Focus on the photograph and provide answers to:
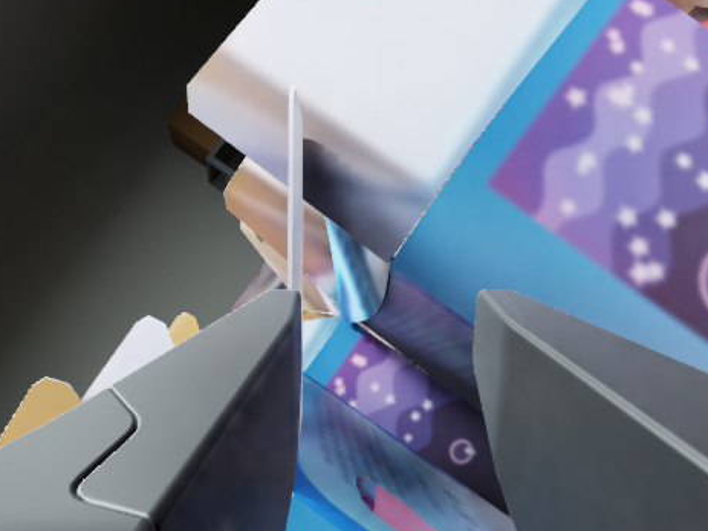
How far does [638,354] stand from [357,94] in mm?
100

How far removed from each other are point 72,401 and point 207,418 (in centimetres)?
16.7

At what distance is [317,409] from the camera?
18.0cm

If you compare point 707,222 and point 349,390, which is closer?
point 707,222

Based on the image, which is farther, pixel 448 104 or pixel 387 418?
pixel 387 418

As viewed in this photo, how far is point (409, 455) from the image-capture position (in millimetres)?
210

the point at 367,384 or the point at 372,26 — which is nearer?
the point at 372,26

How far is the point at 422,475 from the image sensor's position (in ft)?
0.638

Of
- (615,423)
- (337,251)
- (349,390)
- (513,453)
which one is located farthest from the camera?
(349,390)

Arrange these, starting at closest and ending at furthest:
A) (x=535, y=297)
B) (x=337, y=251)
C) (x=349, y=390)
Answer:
(x=535, y=297) → (x=337, y=251) → (x=349, y=390)

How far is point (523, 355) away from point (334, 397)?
0.153 metres

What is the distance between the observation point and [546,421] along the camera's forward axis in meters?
0.064

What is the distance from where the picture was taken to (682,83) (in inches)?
6.38

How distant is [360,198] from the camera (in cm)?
14.3

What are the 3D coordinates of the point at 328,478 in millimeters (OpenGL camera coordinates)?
(-5, -36, -124)

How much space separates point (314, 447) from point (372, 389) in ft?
0.410

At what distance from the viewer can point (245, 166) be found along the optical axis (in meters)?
0.254

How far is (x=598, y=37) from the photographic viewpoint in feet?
0.526

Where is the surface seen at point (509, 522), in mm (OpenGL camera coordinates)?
(47, -78, -220)

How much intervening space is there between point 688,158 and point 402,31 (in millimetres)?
71

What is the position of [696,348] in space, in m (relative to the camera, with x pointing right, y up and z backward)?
(0.071, -0.017, -0.148)

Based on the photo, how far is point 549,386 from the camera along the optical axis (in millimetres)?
63

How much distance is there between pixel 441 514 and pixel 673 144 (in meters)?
0.099
